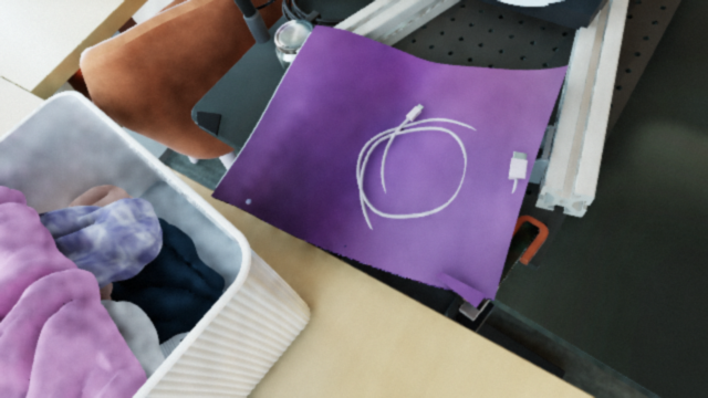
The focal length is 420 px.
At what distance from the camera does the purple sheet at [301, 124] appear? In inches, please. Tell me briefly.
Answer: 17.1 in from the camera.
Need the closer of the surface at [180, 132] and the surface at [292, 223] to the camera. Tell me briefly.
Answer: The surface at [292, 223], I think.
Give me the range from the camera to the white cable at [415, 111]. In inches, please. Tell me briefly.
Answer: 17.0 in.
